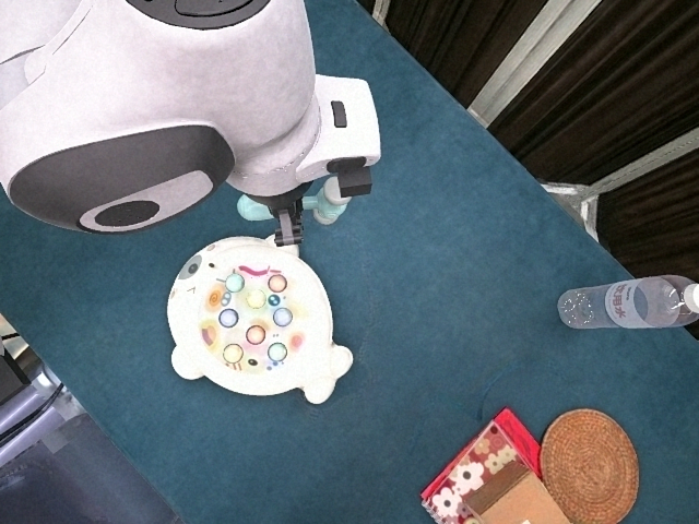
Along the viewing direction, how far away is the clear water bottle at (639, 297) (millimeters)?
505 mm
Along the viewing direction, how far away is the red spiral notebook at (468, 467) (millimeters)?
597 mm
Find the depth of the spot at (526, 284). In millimeters, please.
668 mm
Give me the range from the camera to the spot at (107, 228). In millimeters, please.
241 mm
From where this photo was taken, how far away is the spot at (464, 98) (millimeters)?
1116 mm
Judging by depth only, is the spot at (137, 206) nearer to the viewer than the spot at (409, 170)?
yep
quick q: the spot at (571, 517) under 290 mm from the cam?
nope
